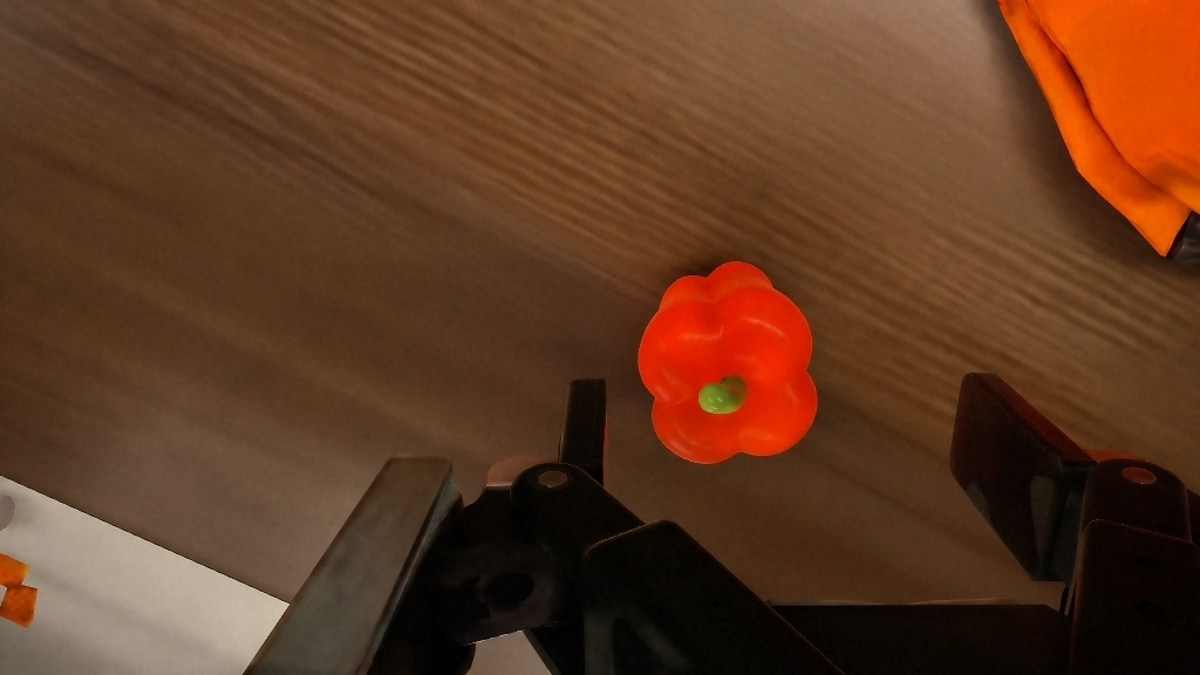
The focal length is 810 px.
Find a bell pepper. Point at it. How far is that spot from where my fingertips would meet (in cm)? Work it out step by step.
Where the fingertips would meet: pixel (775, 402), depth ≈ 16.9 cm
Bell pepper: pixel (736, 347), depth ≈ 20.5 cm
Forward = object depth − fingertip depth = 20.5 − 16.9 = 3.6 cm
Right of the fingertips ≈ -0.2 cm
Down from the fingertips ≈ -1.1 cm
Total distance = √(forward² + right² + down²) = √(3.6² + (-0.2)² + (-1.1)²) = 3.8 cm
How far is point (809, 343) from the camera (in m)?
0.207
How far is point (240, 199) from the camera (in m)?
0.250
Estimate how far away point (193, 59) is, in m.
0.237
